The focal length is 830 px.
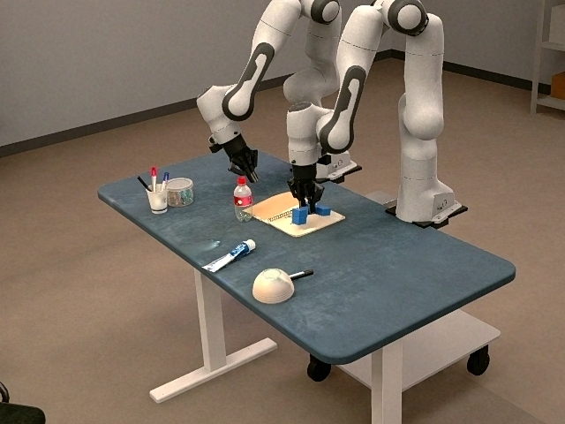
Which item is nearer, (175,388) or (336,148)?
(336,148)

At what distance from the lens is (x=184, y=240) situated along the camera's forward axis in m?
2.571

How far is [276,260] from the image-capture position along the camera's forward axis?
2423mm

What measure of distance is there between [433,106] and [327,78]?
1.786 feet

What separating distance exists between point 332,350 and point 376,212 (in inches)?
31.38

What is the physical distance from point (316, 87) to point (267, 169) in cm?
41.4

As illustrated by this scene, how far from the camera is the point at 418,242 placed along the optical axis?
8.141ft

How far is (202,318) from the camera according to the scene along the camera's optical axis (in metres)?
3.239

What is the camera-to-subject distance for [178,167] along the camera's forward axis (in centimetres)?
314.7

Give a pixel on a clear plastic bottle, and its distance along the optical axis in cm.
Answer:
(242,203), 263.8 cm

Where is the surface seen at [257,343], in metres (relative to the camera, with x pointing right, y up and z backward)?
(-0.106, -0.555, -3.504)

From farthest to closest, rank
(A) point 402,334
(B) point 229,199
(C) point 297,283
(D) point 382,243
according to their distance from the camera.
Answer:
(B) point 229,199, (D) point 382,243, (C) point 297,283, (A) point 402,334

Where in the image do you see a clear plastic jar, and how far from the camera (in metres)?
(180, 196), 2.792 metres

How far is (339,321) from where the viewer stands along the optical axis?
6.896ft

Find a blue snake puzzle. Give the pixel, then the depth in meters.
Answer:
(301, 217), 2.556 meters

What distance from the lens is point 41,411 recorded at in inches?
97.30

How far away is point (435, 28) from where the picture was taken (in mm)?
2370

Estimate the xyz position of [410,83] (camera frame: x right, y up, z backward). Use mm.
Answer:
(376, 378, -2439)

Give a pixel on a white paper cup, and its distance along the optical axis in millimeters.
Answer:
[159, 196], 2733 millimeters

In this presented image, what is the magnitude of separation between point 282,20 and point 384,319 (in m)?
1.019

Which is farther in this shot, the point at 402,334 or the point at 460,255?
the point at 460,255
